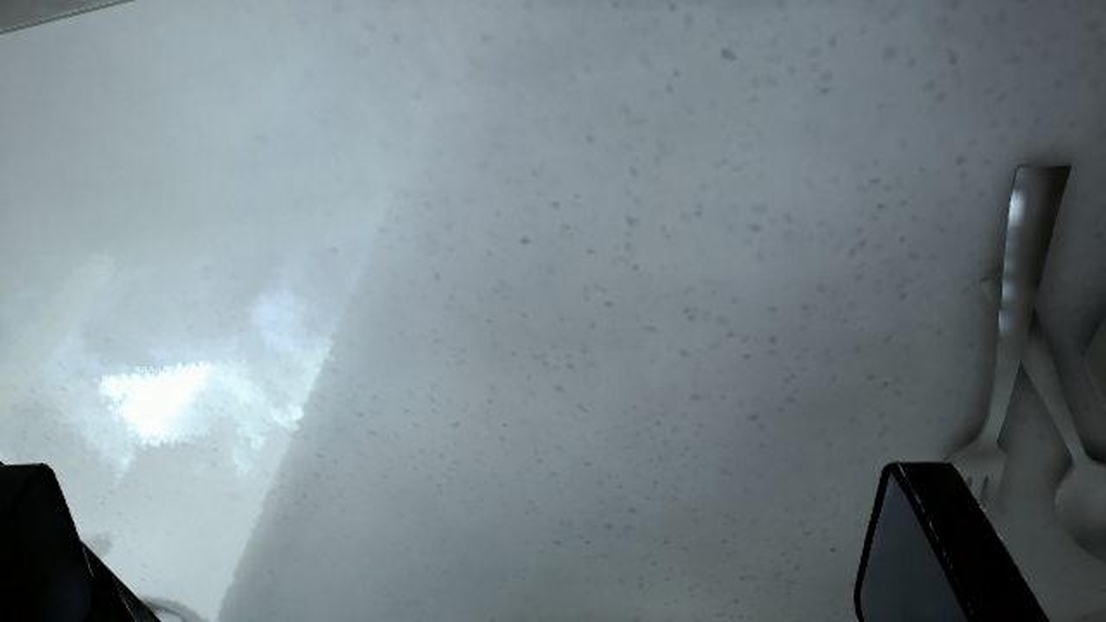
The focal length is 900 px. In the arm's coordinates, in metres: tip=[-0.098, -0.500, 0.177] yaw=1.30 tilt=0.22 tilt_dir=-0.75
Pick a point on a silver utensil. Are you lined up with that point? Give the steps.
Silver utensil: pixel (1020, 266)
Spot straight below the gripper: above the picture
Offset right in the picture ≈ 0.151 m
Offset up in the picture ≈ -0.109 m
Picture right, in the arm's axes = (cos(yaw), sin(yaw)) = (cos(1.30), sin(1.30)) = (0.267, 0.964)
Picture up, in the arm's axes = (-sin(yaw), cos(yaw)) = (-0.964, 0.267)
Move = offset right * picture right + offset up * picture up = 0.151 * (0.267, 0.964) + (-0.109) * (-0.964, 0.267) = (0.145, 0.116) m
Target = tip + move = (-0.098, -0.500) + (0.145, 0.116) = (0.047, -0.384) m
Length of the move = sqrt(0.145^2 + 0.116^2) = 0.186 m
Lined up (within 0.02 m)? 0.186 >= 0.02, so no
